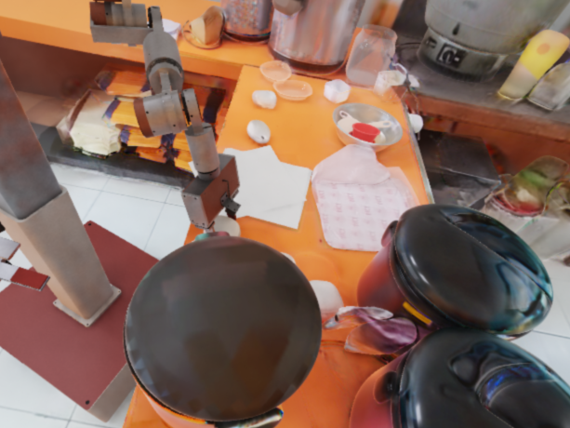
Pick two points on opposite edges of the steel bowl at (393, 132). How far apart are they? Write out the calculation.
Physical size ≈ 23.0 cm
Opposite edges: (332, 118), (401, 135)
Apparent size = sqrt((401 - 332)^2 + (135 - 118)^2) = 71 px
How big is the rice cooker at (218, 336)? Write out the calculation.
Physical size ≈ 27.8 cm
Opposite edges: (167, 422), (272, 248)
Apparent size = sqrt((272 - 167)^2 + (422 - 248)^2) = 203 px
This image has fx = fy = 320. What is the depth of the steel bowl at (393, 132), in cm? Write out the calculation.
Depth = focal length * physical size / apparent size = 320 * 23.0 / 71 = 103.7 cm
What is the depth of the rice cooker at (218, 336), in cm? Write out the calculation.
Depth = focal length * physical size / apparent size = 320 * 27.8 / 203 = 43.8 cm
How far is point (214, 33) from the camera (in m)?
1.446
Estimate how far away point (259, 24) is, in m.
1.475
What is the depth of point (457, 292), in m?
0.499
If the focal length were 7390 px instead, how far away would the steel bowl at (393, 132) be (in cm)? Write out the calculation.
Depth = focal length * physical size / apparent size = 7390 * 23.0 / 71 = 2393.9 cm
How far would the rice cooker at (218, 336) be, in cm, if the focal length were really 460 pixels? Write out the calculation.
Depth = focal length * physical size / apparent size = 460 * 27.8 / 203 = 63.0 cm
